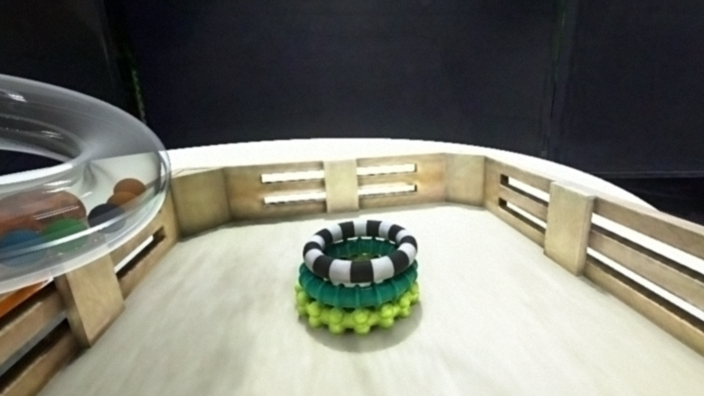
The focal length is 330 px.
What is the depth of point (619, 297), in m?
0.174
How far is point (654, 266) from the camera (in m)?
0.154
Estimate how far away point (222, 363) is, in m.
0.142
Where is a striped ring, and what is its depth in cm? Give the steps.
Location: (375, 268)
Edge pixels: (302, 251), (417, 251)
Apparent size = 417 - 302 = 115 px
Physical size ≈ 5.7 cm
Distance = focal length · physical size / apparent size = 330 · 5.7 / 115 = 16.4 cm
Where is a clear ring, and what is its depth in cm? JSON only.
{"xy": [26, 211], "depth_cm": 6.0}
